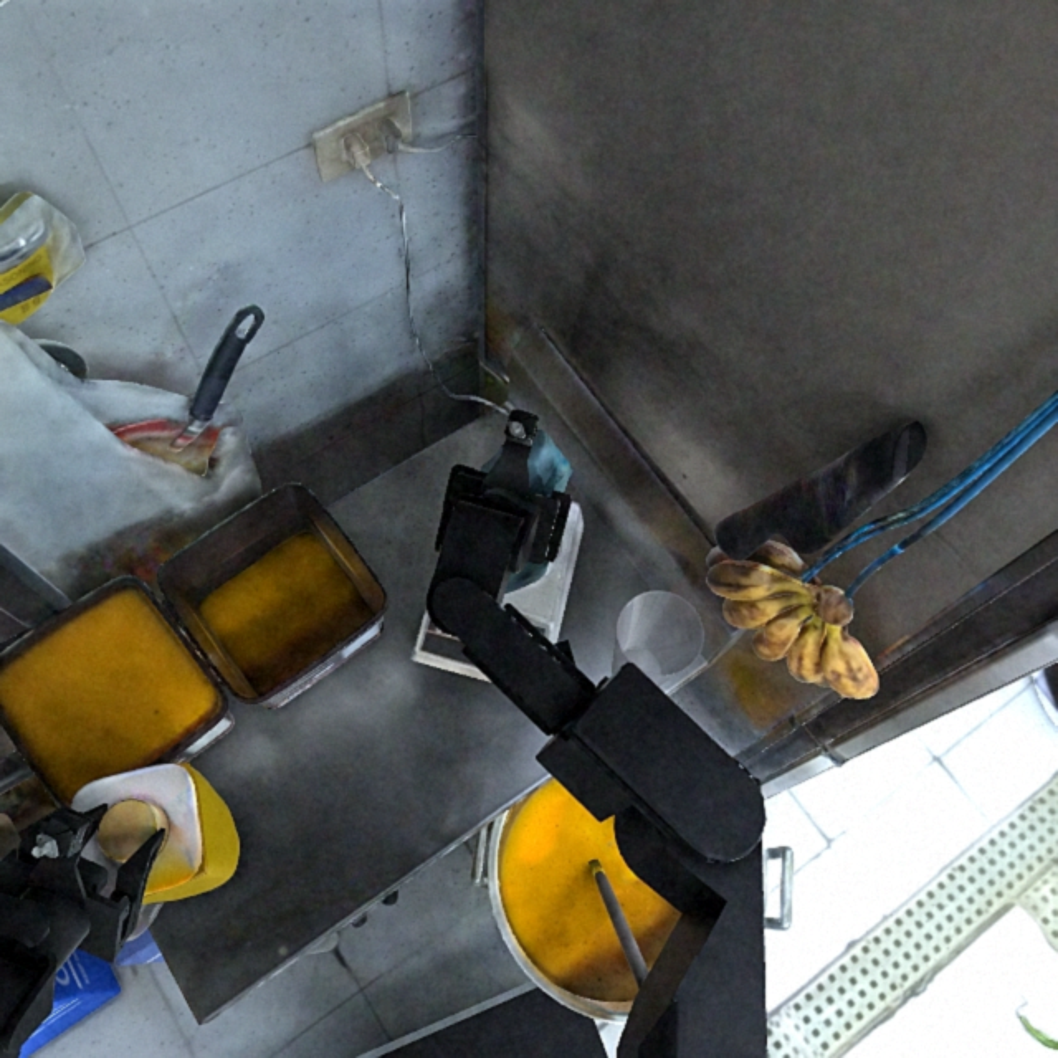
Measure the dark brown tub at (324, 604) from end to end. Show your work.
True span ≈ 19.9 cm
Edge pixels: (199, 651), (352, 541)
Span in the image = √((352 - 199)² + (651 - 541)²) = 188 px
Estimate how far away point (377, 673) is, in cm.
113.7
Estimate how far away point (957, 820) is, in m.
1.970
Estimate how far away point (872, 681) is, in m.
0.866
